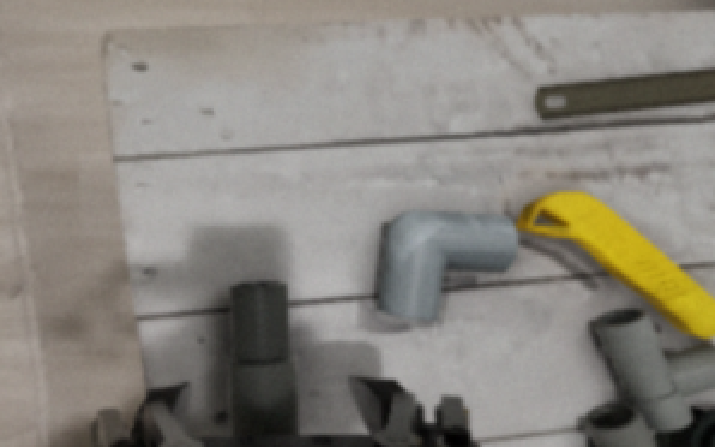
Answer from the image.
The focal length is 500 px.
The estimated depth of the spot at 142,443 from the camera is 14.2 centimeters.
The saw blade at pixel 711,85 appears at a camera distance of 32.0 centimeters.
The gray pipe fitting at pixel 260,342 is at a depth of 22.4 centimeters.
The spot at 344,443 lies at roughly 13.4 centimeters from the camera.
